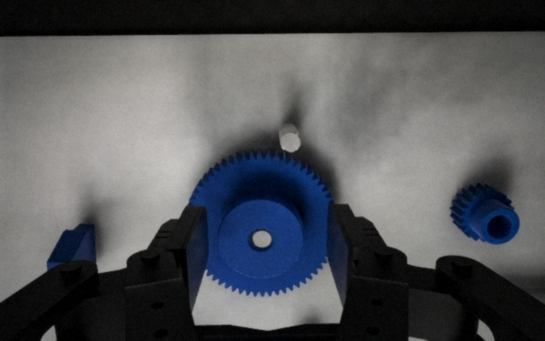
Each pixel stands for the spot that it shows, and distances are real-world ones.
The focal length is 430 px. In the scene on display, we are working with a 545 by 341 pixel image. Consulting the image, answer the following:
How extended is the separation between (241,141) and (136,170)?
0.045 m

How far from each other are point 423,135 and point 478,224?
4.0cm

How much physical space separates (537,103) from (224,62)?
12.6 cm

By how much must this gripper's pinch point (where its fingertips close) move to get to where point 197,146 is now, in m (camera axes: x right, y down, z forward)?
(-0.029, -0.033, 0.021)

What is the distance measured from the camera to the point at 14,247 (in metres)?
0.187

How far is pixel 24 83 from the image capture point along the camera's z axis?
0.169 meters

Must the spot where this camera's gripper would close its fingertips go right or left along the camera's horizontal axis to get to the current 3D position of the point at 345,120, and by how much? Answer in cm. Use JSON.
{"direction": "right", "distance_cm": 3.1}

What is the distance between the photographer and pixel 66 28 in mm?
166

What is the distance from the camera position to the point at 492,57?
6.58 inches

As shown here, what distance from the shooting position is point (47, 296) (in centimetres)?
9.6

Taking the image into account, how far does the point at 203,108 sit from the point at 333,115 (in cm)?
5.2

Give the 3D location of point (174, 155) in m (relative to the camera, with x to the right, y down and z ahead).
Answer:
(-0.040, -0.006, 0.177)

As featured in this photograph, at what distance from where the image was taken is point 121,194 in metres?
0.181

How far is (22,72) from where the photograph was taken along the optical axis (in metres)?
0.167

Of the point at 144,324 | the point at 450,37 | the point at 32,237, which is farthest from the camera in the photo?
the point at 32,237

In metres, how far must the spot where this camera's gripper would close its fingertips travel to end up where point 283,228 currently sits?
0.011

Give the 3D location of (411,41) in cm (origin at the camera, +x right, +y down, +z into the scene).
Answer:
(5.4, -5.0, 16.5)

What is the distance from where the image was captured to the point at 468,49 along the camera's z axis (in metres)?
0.166

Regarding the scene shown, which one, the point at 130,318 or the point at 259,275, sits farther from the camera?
the point at 259,275

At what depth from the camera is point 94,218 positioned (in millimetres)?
184

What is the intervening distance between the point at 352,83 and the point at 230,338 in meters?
0.116

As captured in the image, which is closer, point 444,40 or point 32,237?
point 444,40

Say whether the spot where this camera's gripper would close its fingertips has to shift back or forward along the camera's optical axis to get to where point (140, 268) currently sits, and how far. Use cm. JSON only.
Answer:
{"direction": "back", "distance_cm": 4.7}

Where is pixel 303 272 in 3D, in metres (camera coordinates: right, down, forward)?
(0.013, 0.043, 0.180)

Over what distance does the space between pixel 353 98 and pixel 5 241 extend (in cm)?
16.0

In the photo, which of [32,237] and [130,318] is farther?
[32,237]

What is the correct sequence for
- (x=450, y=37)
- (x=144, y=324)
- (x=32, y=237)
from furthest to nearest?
1. (x=32, y=237)
2. (x=450, y=37)
3. (x=144, y=324)
